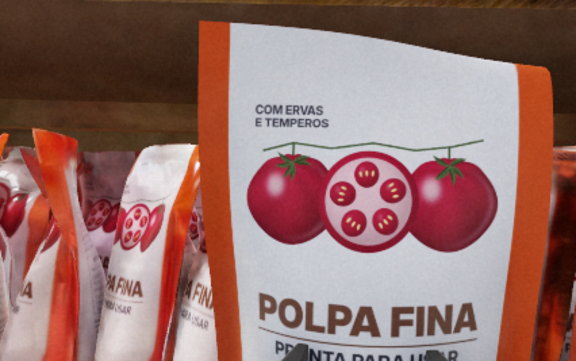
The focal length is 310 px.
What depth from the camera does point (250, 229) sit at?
105 mm

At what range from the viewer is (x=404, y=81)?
98 mm

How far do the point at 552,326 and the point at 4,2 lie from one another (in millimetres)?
585

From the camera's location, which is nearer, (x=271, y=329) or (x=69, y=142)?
(x=271, y=329)

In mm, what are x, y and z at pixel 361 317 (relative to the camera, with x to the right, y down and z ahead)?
(22, 40, 85)

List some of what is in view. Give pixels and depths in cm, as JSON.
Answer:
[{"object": "standing white sachet", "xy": [146, 331], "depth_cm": 18.9}]

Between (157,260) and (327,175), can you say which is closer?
(327,175)

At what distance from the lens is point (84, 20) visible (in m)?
0.463

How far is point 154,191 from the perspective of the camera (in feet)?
0.737

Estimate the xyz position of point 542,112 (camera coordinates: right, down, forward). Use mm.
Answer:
(81, -22, 85)

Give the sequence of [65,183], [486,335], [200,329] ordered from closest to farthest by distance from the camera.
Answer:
[486,335]
[200,329]
[65,183]

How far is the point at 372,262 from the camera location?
0.087 metres

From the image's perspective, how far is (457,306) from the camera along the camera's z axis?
8.1 centimetres

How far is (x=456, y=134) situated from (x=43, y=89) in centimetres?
93.8

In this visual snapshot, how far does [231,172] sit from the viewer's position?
10.9 centimetres

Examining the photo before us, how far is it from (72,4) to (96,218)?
0.263m

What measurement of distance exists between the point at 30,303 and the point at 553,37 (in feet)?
1.758

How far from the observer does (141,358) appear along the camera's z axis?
7.38 inches
